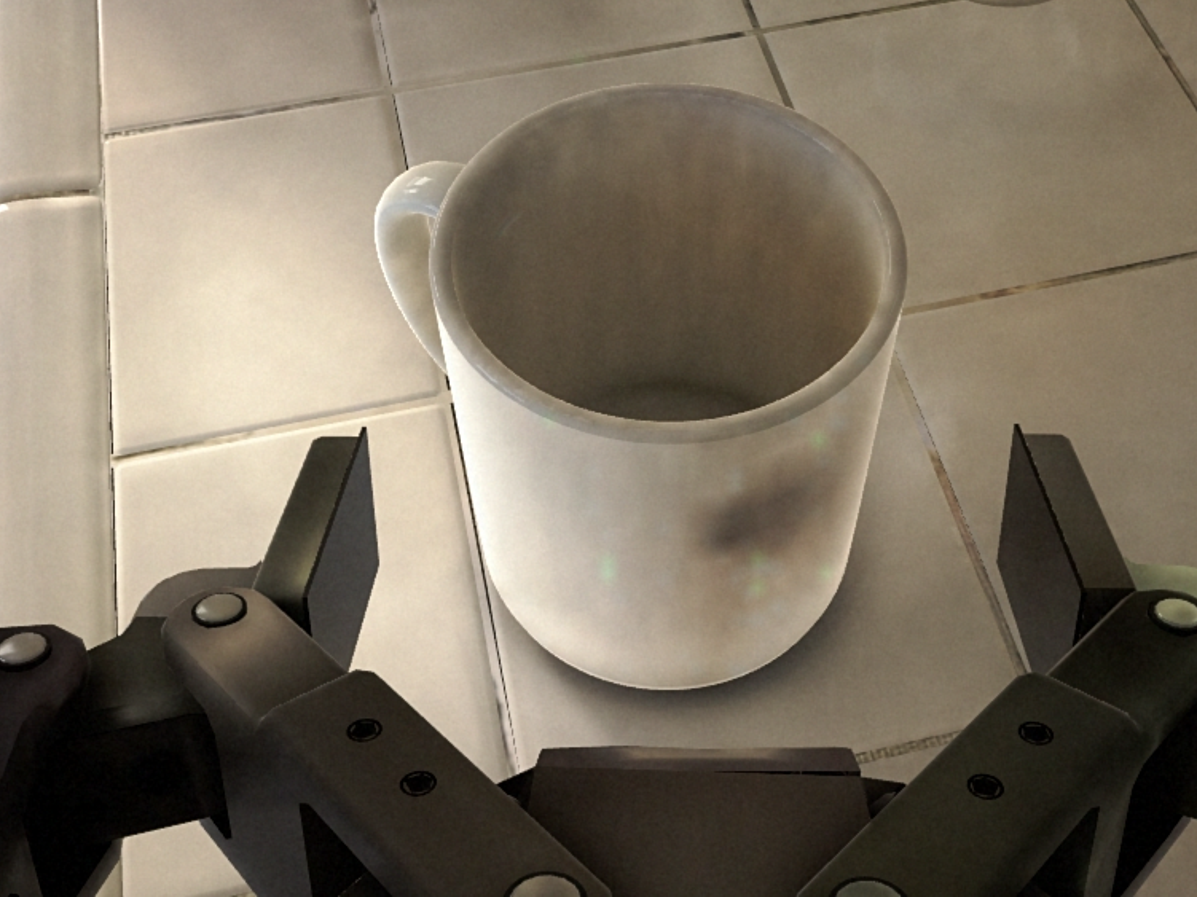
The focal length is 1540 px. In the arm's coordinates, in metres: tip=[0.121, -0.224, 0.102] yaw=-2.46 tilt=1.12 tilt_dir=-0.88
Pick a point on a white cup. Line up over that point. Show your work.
White cup: at (706, 518)
Spot straight below the gripper: (677, 784)
Gap right in the image ≈ 0.005 m
Gap up in the image ≈ 0.019 m
Image right, in the arm's axes = (cos(yaw), sin(yaw)) = (cos(-2.46), sin(-2.46)) = (-0.777, -0.630)
Image up, in the arm's axes = (-sin(yaw), cos(yaw)) = (0.630, -0.777)
Move = gap right × image right + gap up × image up = 0.005 × (-0.777, -0.630) + 0.019 × (0.630, -0.777) = (0.008, -0.018) m
Target = tip + move = (0.121, -0.224) + (0.008, -0.018) = (0.129, -0.242) m
Length of the move = √(0.008² + (-0.018)²) = 0.01970 m
Already lined up (within 0.02 m)? 0.01970 < 0.02, so yes
